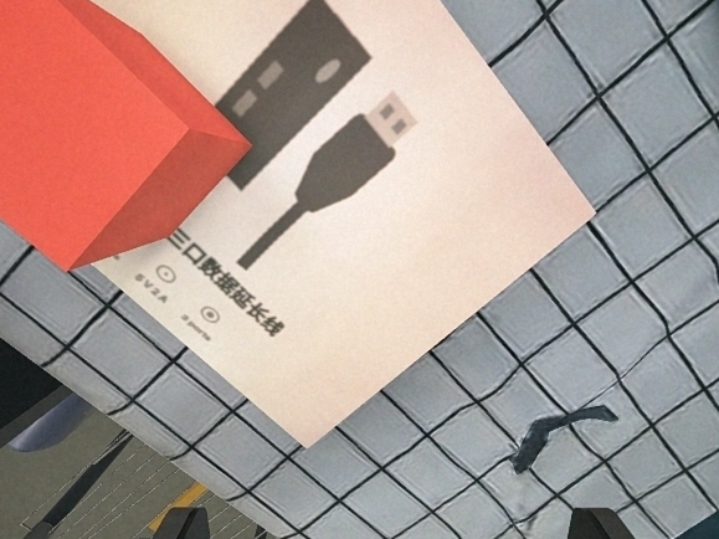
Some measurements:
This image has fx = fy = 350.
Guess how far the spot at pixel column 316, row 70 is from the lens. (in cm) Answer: 11.9 cm
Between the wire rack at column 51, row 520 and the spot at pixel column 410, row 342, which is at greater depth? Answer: The wire rack at column 51, row 520
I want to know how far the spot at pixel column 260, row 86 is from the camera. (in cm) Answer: 12.0 cm
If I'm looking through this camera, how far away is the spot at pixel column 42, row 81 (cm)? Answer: 7.5 cm
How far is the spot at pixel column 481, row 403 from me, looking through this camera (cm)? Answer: 21.4 cm
